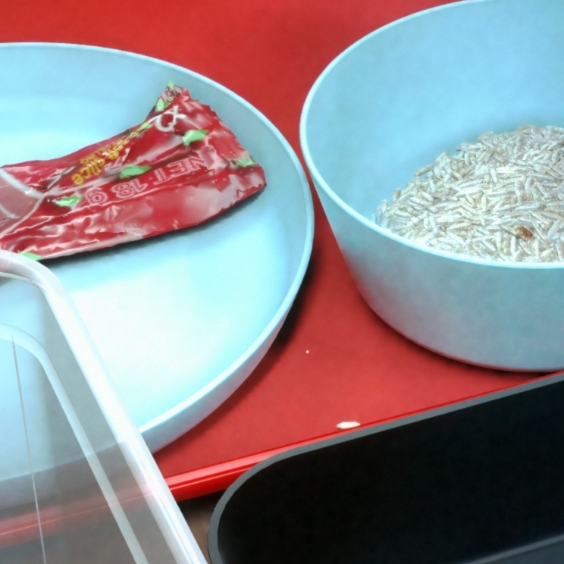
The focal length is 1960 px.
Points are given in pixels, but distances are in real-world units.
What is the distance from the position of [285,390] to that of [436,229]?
0.209ft

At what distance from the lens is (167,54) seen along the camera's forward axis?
619 mm

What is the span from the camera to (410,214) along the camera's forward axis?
1.760 ft

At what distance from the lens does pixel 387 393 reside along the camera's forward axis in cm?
49.2

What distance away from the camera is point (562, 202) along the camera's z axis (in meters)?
0.507

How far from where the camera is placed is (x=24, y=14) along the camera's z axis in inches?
25.30

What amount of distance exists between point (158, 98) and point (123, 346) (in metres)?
0.088

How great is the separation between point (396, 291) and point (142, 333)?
7.2cm

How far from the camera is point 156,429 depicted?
0.458 metres

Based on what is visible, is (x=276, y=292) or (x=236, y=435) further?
(x=276, y=292)

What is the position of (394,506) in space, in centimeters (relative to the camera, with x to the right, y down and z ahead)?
(2.5, 5.0, 43.4)

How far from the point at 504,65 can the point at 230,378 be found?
138mm

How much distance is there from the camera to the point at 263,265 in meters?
0.529

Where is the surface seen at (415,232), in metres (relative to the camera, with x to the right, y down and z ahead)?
(0.036, -0.013, 0.525)

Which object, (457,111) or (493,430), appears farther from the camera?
(457,111)

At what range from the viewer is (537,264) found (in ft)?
1.481

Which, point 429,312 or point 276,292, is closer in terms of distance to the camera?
point 429,312
